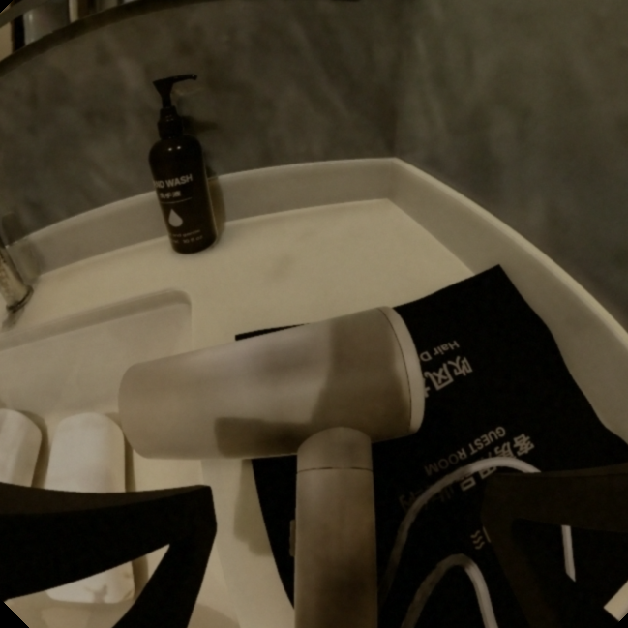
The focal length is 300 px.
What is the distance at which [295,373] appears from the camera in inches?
4.91

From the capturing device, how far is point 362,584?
0.08 metres

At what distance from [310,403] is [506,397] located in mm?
152

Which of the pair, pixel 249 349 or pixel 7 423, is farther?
pixel 7 423

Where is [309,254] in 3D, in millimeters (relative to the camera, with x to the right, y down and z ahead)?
(-5, -62, 310)

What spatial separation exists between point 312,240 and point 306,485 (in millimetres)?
269

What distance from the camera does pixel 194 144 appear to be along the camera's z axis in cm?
24.6

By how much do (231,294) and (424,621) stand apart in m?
0.28

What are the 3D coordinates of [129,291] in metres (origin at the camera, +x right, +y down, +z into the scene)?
(-0.195, -0.022, 0.274)

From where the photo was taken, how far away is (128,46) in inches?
7.30

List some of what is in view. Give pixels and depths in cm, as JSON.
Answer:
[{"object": "chrome tap", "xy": [12, 293], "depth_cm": 24.5}, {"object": "dark soap pump bottle", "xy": [191, 231], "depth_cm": 29.6}, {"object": "hair dryer cord", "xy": [414, 614], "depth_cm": 7.5}]

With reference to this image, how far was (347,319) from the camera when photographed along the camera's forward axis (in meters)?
0.14

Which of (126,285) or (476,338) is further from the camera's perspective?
(126,285)

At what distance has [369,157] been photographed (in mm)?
376

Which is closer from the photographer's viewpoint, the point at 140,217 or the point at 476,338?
the point at 476,338

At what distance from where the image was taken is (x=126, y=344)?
290 millimetres

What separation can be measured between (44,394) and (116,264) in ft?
0.70

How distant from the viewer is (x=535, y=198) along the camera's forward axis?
0.20 metres
